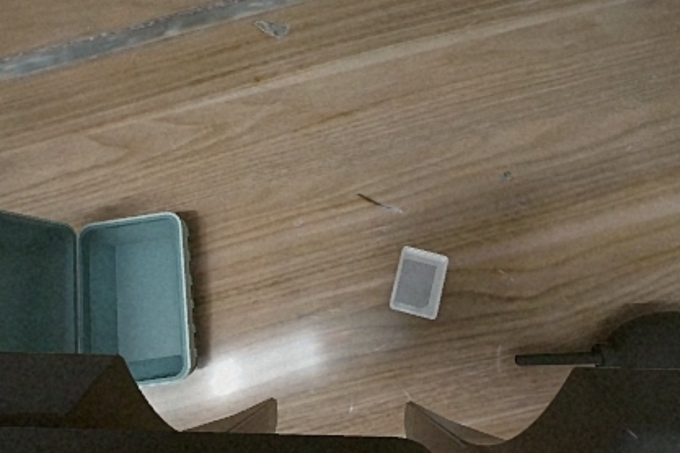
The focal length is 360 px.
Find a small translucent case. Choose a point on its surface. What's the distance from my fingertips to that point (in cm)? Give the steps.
Where the fingertips would meet: pixel (341, 409), depth ≈ 14.9 cm
Small translucent case: pixel (423, 284), depth ≈ 26.0 cm
Forward = object depth - fingertip depth = 26.0 - 14.9 = 11.1 cm
Right of the fingertips ≈ 5.7 cm
Down from the fingertips ≈ -3.2 cm
Total distance = sqrt(forward^2 + right^2 + down^2) = sqrt(11.1^2 + 5.7^2 + (-3.2)^2) = 12.9 cm
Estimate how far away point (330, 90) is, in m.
0.297
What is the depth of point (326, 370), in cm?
26.0
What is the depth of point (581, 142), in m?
0.280
